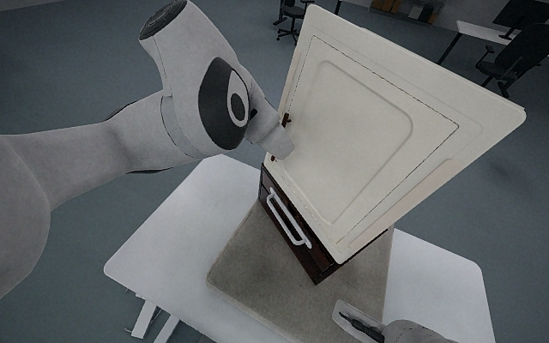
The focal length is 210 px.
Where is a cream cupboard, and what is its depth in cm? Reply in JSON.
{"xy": [399, 145], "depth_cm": 30.4}
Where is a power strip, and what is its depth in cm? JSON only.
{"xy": [138, 330], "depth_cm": 119.0}
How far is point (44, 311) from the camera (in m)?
1.215
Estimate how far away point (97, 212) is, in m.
1.609
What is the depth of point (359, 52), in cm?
31.0
